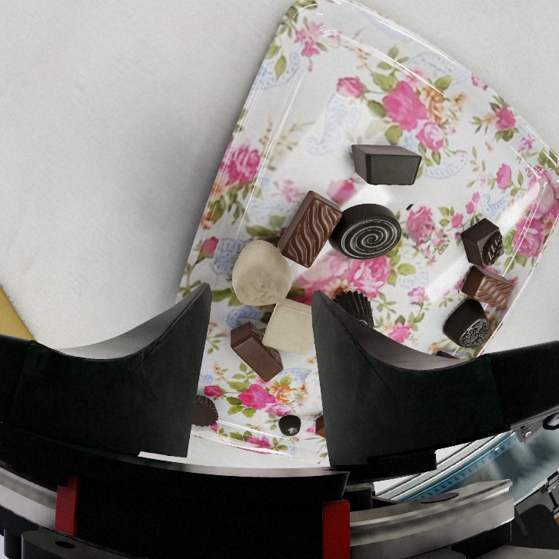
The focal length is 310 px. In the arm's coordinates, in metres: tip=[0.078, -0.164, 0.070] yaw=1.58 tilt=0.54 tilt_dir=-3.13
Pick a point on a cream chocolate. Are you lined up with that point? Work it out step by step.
Cream chocolate: at (251, 270)
Going straight down, the gripper lands at: (259, 279)
Gap right in the image: about -0.005 m
Gap up in the image: about 0.004 m
Image right, in the arm's axes = (cos(yaw), sin(yaw)) = (cos(1.58), sin(1.58)) = (-0.009, 1.000)
Image up, in the arm's axes = (-sin(yaw), cos(yaw)) = (-1.000, -0.009)
Move = gap right * image right + gap up * image up = -0.005 * (-0.009, 1.000) + 0.004 * (-1.000, -0.009) = (-0.004, -0.005) m
New position = tip + move = (0.078, -0.164) + (-0.004, -0.005) = (0.074, -0.169) m
Length of the move = sqrt((-0.004)^2 + (-0.005)^2) = 0.006 m
Lined up (within 0.02 m)? 0.006 < 0.02, so yes
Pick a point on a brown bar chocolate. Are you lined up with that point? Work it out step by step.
Brown bar chocolate: at (303, 239)
Going straight down, the gripper lands at: (259, 279)
Gap right in the image: about 0.020 m
Gap up in the image: about 0.018 m
Image right, in the arm's axes = (cos(yaw), sin(yaw)) = (cos(1.58), sin(1.58)) = (-0.009, 1.000)
Image up, in the arm's axes = (-sin(yaw), cos(yaw)) = (-1.000, -0.009)
Move = gap right * image right + gap up * image up = 0.020 * (-0.009, 1.000) + 0.018 * (-1.000, -0.009) = (-0.018, 0.020) m
New position = tip + move = (0.078, -0.164) + (-0.018, 0.020) = (0.060, -0.144) m
Length of the move = sqrt((-0.018)^2 + 0.020^2) = 0.027 m
Lined up (within 0.02 m)? 0.027 >= 0.02, so no
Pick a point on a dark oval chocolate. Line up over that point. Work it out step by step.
Dark oval chocolate: at (352, 234)
Going straight down, the gripper lands at: (259, 279)
Gap right in the image: about 0.044 m
Gap up in the image: about 0.022 m
Image right, in the arm's axes = (cos(yaw), sin(yaw)) = (cos(1.58), sin(1.58)) = (-0.009, 1.000)
Image up, in the arm's axes = (-sin(yaw), cos(yaw)) = (-1.000, -0.009)
Move = gap right * image right + gap up * image up = 0.044 * (-0.009, 1.000) + 0.022 * (-1.000, -0.009) = (-0.022, 0.044) m
New position = tip + move = (0.078, -0.164) + (-0.022, 0.044) = (0.056, -0.120) m
Length of the move = sqrt((-0.022)^2 + 0.044^2) = 0.049 m
Already lined up (within 0.02 m)? 0.049 >= 0.02, so no
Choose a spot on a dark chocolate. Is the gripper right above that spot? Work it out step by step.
Dark chocolate: at (397, 168)
Going straight down, the gripper lands at: (259, 279)
Gap right in the image: about 0.059 m
Gap up in the image: about 0.055 m
Image right, in the arm's axes = (cos(yaw), sin(yaw)) = (cos(1.58), sin(1.58)) = (-0.009, 1.000)
Image up, in the arm's axes = (-sin(yaw), cos(yaw)) = (-1.000, -0.009)
Move = gap right * image right + gap up * image up = 0.059 * (-0.009, 1.000) + 0.055 * (-1.000, -0.009) = (-0.056, 0.059) m
New position = tip + move = (0.078, -0.164) + (-0.056, 0.059) = (0.022, -0.105) m
Length of the move = sqrt((-0.056)^2 + 0.059^2) = 0.081 m
Lined up (within 0.02 m)? 0.081 >= 0.02, so no
